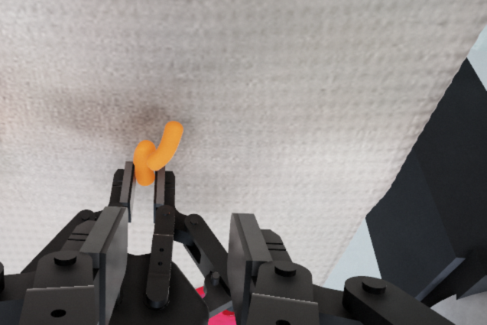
<question>Move the jaws to point at the point at [255, 5]: how far each way?
(A) left 3.9 cm and down 7.9 cm
(B) left 3.9 cm and up 7.9 cm
(C) right 3.9 cm and up 7.9 cm
(D) right 3.9 cm and down 7.9 cm</question>
<answer>C</answer>
<question>How far ahead, along the approach direction, is the point at [255, 5] from the gripper fingers?
(A) 14.1 cm
(B) 29.1 cm</question>
<answer>A</answer>
<question>how far is the point at [180, 297] in front of gripper along the direction its pointing
(A) 15.0 cm
(B) 10.5 cm
(C) 5.1 cm
(D) 7.3 cm</question>
<answer>B</answer>
<question>Can you confirm the jaws are lined up with the point at [180, 297] to within 5 cm?
(A) No
(B) Yes</question>
<answer>A</answer>
